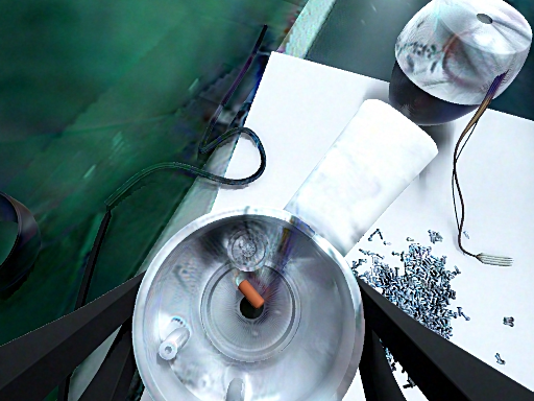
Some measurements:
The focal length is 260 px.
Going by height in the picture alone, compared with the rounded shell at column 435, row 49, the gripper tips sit lower.
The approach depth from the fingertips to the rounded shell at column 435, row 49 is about 17.0 cm.
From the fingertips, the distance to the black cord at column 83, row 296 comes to 16.2 cm.
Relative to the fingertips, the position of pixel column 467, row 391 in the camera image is lower.
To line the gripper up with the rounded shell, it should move 14.4 cm right and 9.3 cm up.
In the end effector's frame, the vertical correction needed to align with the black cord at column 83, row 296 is 7.3 cm down.
